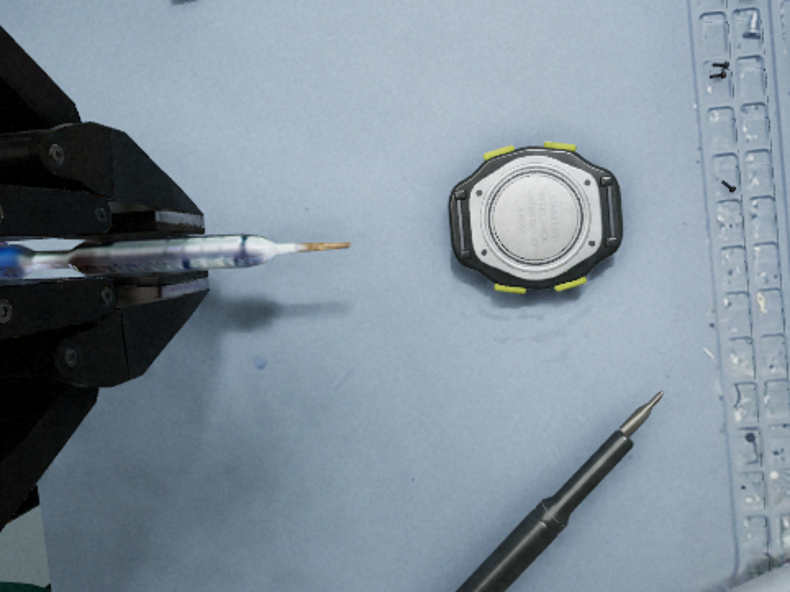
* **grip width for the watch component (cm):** 3.6
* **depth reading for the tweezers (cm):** 17.8
